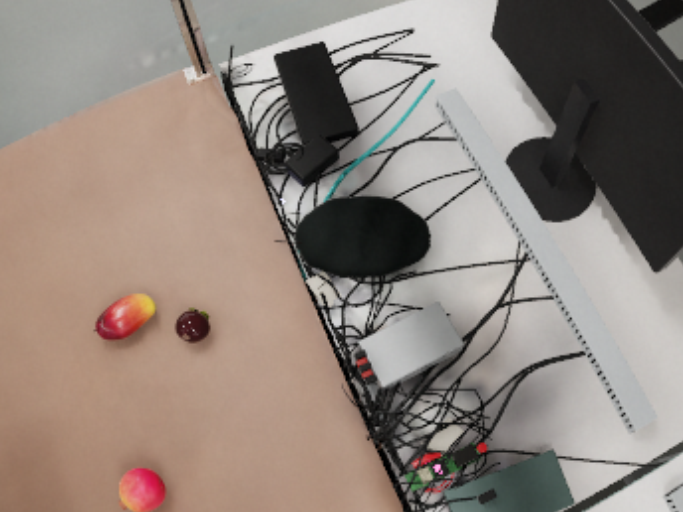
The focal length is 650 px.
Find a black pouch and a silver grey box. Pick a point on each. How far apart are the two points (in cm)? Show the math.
Black pouch: at (372, 243), depth ~ 119.5 cm
Silver grey box: at (394, 344), depth ~ 111.6 cm
Gap across the image ~ 18.0 cm
Depth gap = 119.5 - 111.6 = 7.9 cm
Distance = sqrt(gap across the image**2 + depth gap**2) = sqrt(18.0**2 + 7.9**2) = 19.7 cm
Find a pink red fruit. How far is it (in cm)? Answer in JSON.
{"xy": [141, 495], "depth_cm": 95.9}
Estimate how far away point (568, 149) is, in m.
1.157
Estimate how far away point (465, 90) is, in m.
1.404
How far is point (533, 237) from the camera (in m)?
1.206
